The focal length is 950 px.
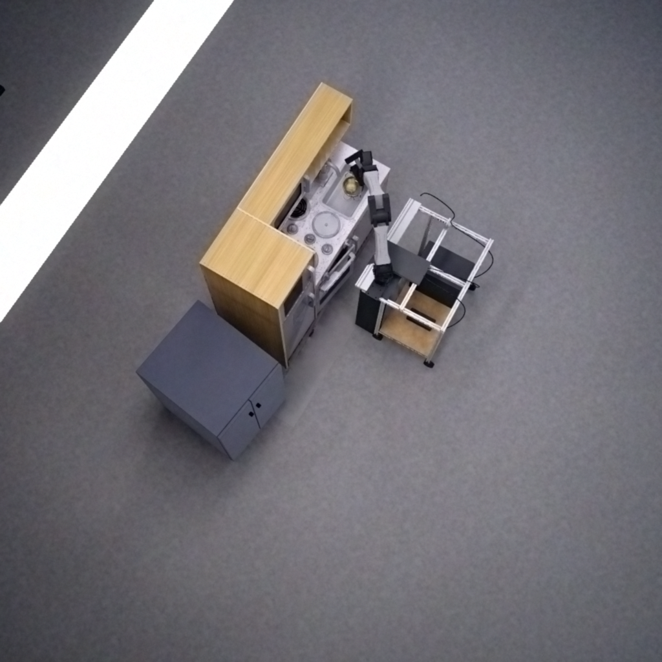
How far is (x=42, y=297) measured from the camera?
5002 millimetres

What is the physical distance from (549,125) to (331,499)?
94.12 inches

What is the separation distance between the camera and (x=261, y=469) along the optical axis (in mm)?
4784

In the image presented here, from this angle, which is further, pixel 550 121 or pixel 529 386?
pixel 550 121

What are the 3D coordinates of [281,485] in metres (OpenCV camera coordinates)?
(-0.247, 0.770, 4.765)

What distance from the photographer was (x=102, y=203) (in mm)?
5144

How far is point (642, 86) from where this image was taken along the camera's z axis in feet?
17.658

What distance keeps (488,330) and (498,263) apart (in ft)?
1.232

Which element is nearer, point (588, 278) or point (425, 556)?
point (425, 556)

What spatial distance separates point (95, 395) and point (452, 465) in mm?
1847

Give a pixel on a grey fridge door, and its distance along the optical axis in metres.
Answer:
(297,317), 4.442 metres

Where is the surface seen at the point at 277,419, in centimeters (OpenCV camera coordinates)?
(-27.1, 44.9, 485.2)

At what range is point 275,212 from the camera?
13.143 ft

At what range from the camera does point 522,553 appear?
4.695 m

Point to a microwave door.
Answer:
[304,185]

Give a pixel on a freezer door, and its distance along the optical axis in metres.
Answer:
(309, 269), 3.992 metres

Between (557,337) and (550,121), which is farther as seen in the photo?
(550,121)

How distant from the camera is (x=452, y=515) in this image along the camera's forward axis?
4739mm

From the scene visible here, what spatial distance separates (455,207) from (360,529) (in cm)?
179.6

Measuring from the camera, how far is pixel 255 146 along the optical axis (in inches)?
206.59
